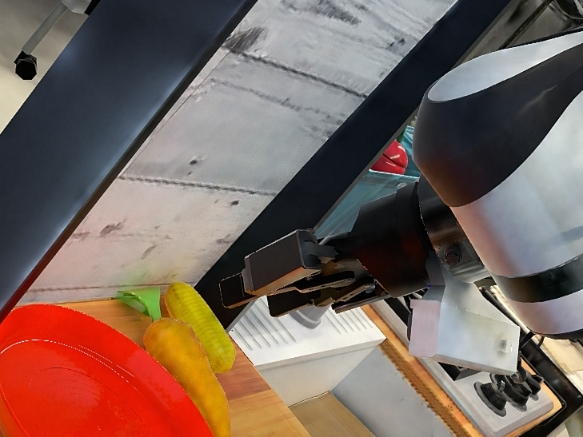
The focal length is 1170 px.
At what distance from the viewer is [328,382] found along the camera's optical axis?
49.70 inches

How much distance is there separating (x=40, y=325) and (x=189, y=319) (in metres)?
0.165

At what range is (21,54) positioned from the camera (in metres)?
2.634

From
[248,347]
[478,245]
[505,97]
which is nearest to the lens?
[505,97]

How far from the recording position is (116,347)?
819 mm

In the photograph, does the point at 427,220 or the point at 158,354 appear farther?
the point at 158,354

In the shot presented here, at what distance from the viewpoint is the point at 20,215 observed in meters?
0.666

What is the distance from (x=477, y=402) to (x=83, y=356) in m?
0.611

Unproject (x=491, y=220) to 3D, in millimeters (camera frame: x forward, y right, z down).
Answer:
(657, 112, 1)

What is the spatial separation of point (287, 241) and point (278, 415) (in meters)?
0.201

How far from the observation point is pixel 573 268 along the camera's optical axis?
0.658 m

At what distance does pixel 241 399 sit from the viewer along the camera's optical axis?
3.038 feet

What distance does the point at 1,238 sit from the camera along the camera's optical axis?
2.204 ft

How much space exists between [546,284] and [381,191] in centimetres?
46.8

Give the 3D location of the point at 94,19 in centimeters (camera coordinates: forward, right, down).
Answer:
(64.8, -10.9, -11.0)

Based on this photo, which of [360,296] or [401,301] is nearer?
[360,296]

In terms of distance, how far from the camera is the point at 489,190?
25.35 inches
